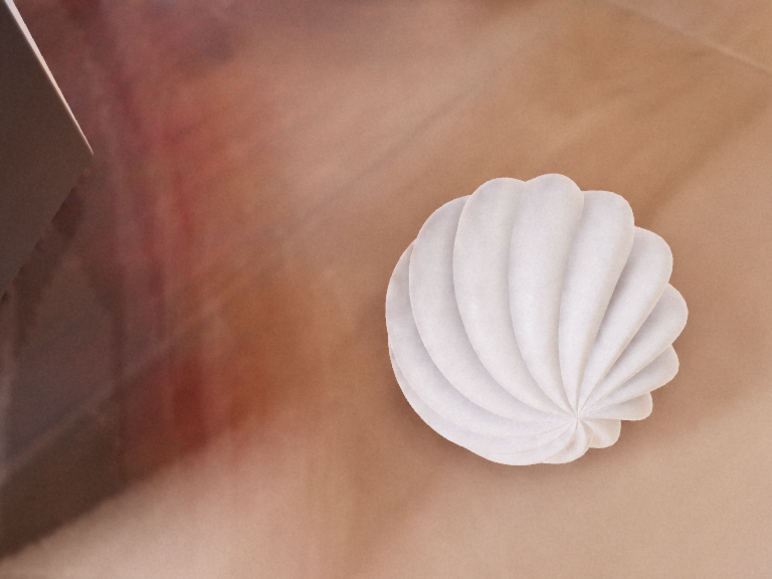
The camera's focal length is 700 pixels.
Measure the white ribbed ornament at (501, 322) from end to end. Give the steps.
True span ≈ 5.8 cm
Opposite edges: (388, 332), (687, 307)
Span in the image = √((687 − 388)² + (332 − 307)²) = 300 px
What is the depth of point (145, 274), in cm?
19.8
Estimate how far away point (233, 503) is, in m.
0.162
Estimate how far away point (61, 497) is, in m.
0.163
